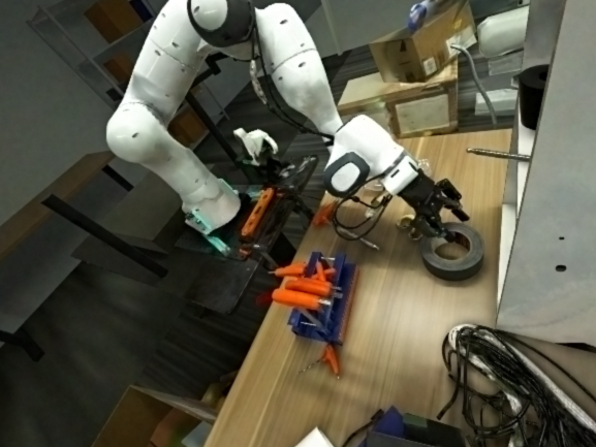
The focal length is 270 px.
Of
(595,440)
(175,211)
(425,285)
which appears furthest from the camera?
(175,211)

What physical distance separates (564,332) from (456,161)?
0.522 m

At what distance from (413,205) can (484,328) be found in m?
0.266

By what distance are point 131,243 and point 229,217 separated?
53.0 centimetres

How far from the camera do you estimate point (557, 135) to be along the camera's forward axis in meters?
0.195

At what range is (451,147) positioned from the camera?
82.6 centimetres

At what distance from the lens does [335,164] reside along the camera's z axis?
22.79 inches

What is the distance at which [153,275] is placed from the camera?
3.128 ft

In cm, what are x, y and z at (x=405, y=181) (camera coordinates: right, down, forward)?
(20.7, -8.2, 50.7)

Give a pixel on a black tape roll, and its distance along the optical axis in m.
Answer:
(468, 262), 0.544 m

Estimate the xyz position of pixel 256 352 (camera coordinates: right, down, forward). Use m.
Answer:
(-0.102, 0.322, 0.688)

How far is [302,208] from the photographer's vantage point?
921 millimetres

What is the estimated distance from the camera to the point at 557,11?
341mm

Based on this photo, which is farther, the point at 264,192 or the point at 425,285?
the point at 264,192

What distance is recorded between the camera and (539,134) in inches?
7.88

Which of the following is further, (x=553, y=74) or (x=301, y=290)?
(x=301, y=290)

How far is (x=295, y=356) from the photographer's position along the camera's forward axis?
0.636 meters

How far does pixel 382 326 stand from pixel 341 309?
97 mm
